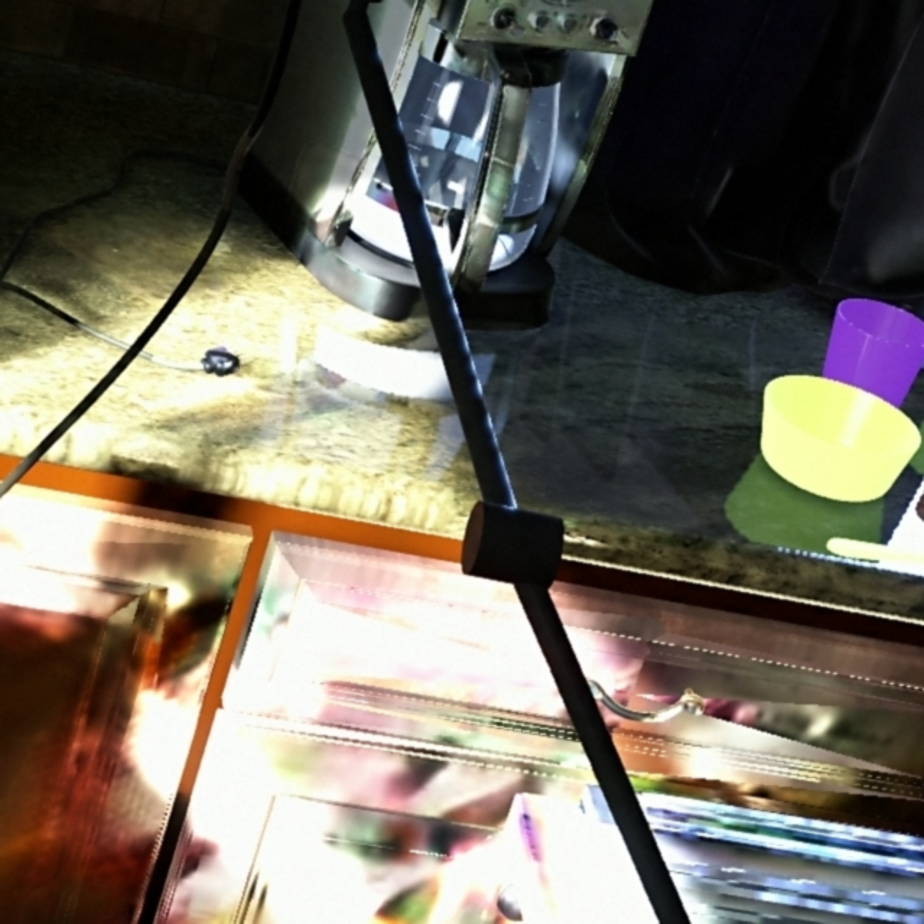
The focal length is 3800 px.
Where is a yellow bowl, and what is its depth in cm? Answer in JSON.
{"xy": [813, 416], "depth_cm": 281.6}
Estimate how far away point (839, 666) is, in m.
2.704
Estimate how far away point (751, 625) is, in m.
2.678
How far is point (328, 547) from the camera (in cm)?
258.3
